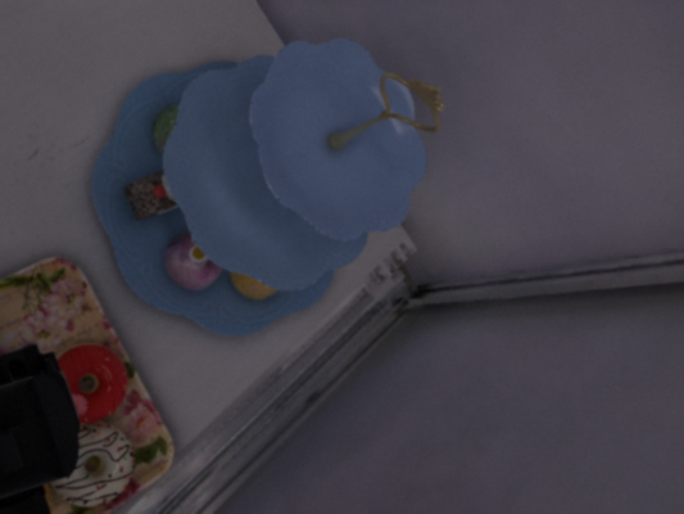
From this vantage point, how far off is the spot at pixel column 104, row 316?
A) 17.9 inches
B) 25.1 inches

B

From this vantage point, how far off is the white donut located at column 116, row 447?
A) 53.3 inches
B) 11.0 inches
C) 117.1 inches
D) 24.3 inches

D

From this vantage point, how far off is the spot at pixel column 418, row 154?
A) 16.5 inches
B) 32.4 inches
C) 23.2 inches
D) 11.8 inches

C

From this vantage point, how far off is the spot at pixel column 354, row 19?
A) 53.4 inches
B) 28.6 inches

B

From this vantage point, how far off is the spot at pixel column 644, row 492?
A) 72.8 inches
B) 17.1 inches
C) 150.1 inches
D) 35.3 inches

B

